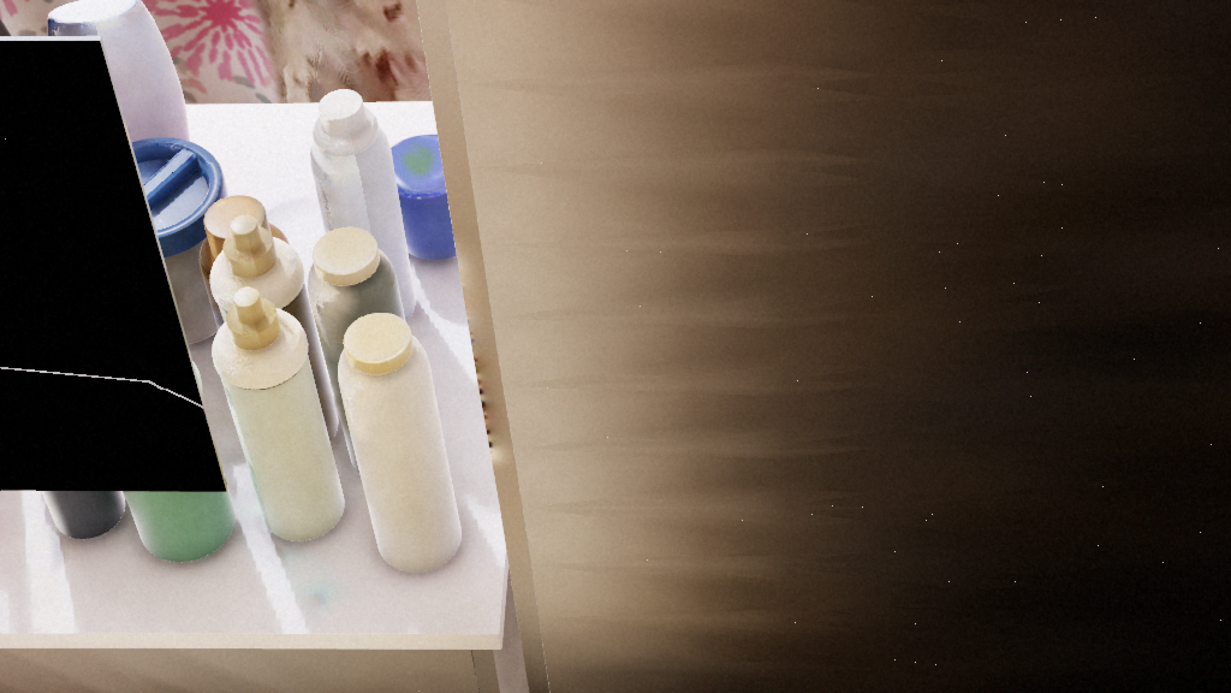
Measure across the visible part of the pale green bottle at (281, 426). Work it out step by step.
Physical size ~ 4.6 cm
Edge pixels: (239, 438), (323, 416)
Apparent size = sqrt((323 - 239)**2 + (438 - 416)**2) = 87 px
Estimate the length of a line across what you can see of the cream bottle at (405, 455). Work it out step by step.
Physical size ~ 4.7 cm
Edge pixels: (358, 464), (445, 448)
Apparent size = sqrt((445 - 358)**2 + (464 - 448)**2) = 88 px
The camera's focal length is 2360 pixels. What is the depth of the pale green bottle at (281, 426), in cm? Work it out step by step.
Distance from the camera = focal length * physical size / apparent size = 2360 * 4.6 / 87 = 124.8 cm
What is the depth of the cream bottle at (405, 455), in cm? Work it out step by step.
Distance from the camera = focal length * physical size / apparent size = 2360 * 4.7 / 88 = 126.0 cm
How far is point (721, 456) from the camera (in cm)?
117.3
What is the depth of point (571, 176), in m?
1.03
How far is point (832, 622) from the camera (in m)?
1.28
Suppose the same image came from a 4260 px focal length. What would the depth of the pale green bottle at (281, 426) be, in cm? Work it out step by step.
Distance from the camera = focal length * physical size / apparent size = 4260 * 4.6 / 87 = 225.2 cm
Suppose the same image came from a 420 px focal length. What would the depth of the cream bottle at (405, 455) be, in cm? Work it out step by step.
Distance from the camera = focal length * physical size / apparent size = 420 * 4.7 / 88 = 22.4 cm
